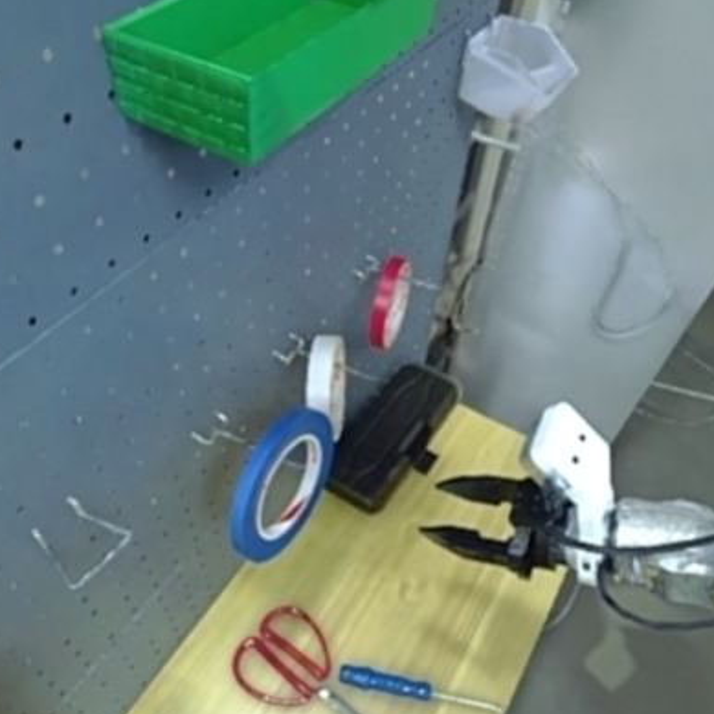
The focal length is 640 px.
What's the as-the-crow-flies distance from the white plastic bin seen at x=518, y=90 to the red handled scissors seen at x=336, y=700?
(A) 588 mm (B) 1059 mm (C) 181 mm (D) 326 mm
A
Given 280 mm, is the blue screwdriver seen at x=362, y=674 nearer the camera than that?
(A) No (B) Yes
A
Looking at this photo, what's the depth of the white plastic bin seen at x=518, y=90?
(A) 604 mm (B) 225 mm (C) 369 mm
A
Tell me the distance from the camera to the red handled scissors seen at x=336, y=700.
(A) 580 mm (B) 327 mm (C) 1030 mm (D) 184 mm
A
